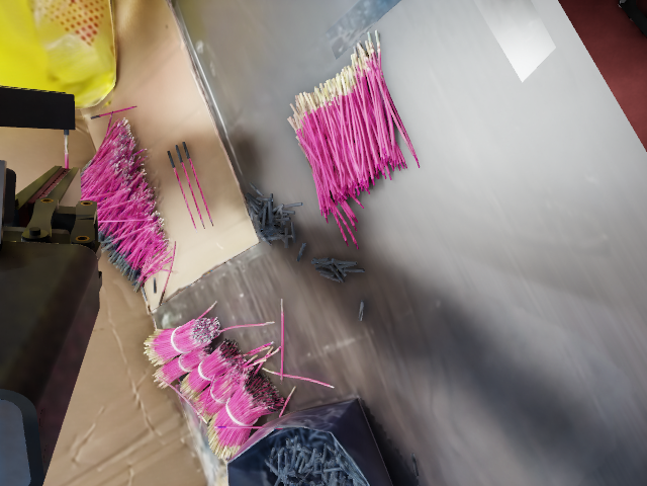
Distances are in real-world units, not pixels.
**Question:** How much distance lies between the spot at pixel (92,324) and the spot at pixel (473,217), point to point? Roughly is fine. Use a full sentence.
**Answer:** The spot at pixel (92,324) and the spot at pixel (473,217) sit about 10 inches from each other.

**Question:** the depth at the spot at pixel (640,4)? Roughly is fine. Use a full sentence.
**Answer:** The spot at pixel (640,4) is at a depth of 31 inches.

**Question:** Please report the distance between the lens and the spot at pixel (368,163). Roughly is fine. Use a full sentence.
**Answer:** Relative to the camera, the spot at pixel (368,163) sits at a depth of 14 inches.

